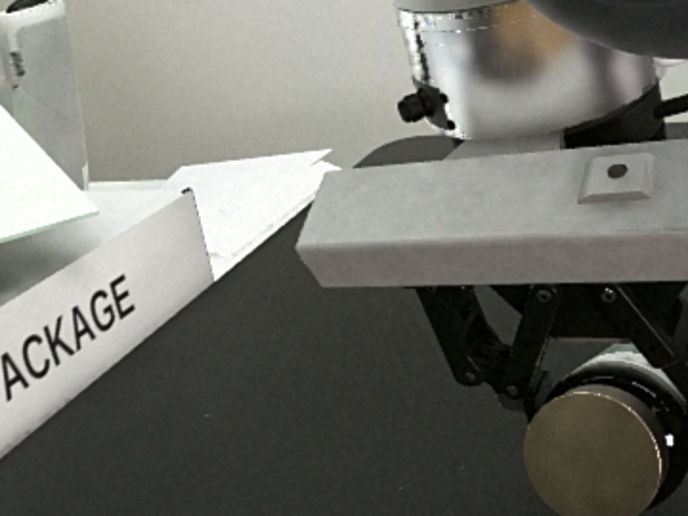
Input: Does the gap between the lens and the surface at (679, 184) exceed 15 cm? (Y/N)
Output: Y
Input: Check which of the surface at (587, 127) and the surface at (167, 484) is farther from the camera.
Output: surface at (167, 484)
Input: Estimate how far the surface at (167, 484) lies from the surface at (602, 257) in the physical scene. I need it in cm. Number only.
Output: 42.0
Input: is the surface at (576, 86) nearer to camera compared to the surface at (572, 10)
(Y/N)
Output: N
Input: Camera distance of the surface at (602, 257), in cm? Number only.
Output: 28.8
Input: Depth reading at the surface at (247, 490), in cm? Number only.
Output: 61.3
